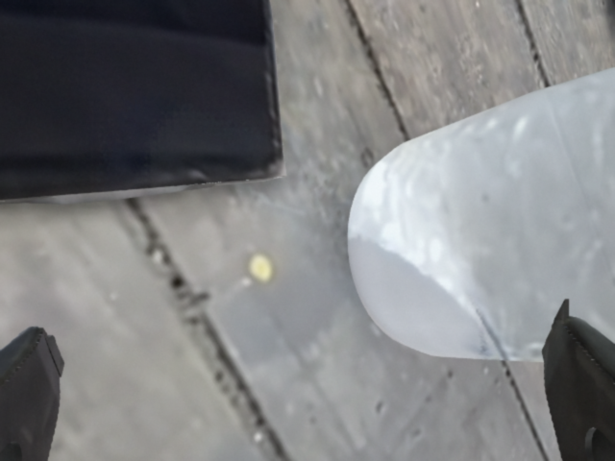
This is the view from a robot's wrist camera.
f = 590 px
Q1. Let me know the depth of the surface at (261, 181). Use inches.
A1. 8.7 inches.

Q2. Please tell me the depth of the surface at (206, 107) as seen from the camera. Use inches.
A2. 8.0 inches.

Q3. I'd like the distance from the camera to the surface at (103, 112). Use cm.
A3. 18.0 centimetres.

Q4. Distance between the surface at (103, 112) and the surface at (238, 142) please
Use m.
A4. 0.050 metres.

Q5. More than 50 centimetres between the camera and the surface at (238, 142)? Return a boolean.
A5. False

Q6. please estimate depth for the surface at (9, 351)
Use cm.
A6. 9.7 centimetres.

